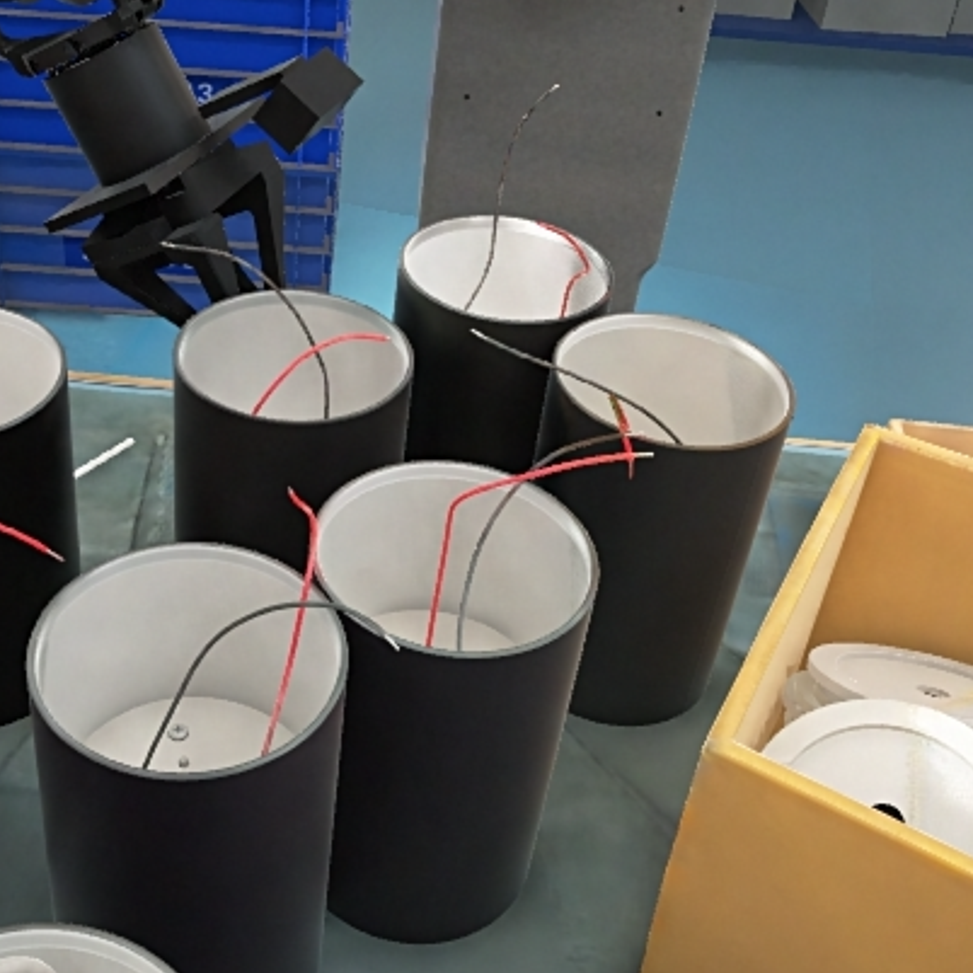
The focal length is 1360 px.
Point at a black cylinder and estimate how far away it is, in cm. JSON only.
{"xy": [177, 717], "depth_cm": 47.5}
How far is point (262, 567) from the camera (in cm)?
44.0
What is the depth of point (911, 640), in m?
0.561
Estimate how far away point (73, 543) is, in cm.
55.9
